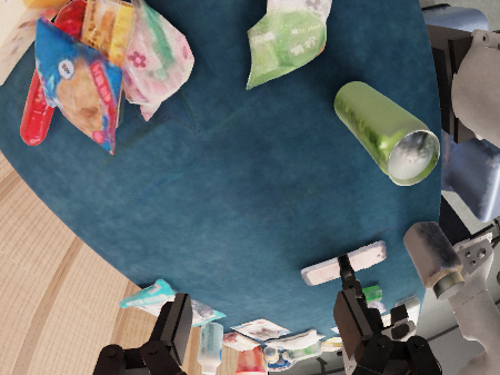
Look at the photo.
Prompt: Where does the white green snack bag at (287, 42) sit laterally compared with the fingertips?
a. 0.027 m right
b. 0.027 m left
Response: a

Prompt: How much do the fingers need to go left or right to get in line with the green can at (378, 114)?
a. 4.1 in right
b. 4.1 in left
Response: a

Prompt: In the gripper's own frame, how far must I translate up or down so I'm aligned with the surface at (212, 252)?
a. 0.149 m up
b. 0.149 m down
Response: b

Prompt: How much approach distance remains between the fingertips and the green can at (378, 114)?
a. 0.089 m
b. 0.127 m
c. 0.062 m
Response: a

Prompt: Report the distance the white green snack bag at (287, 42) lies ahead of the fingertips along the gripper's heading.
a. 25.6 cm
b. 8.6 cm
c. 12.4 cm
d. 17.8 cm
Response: c

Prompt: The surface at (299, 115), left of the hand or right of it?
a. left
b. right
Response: b

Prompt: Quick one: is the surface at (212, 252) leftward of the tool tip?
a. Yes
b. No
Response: a

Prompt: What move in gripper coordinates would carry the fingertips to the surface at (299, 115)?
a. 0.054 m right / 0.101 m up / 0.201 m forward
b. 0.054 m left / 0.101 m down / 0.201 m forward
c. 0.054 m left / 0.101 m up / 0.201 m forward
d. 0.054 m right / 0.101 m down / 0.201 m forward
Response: a

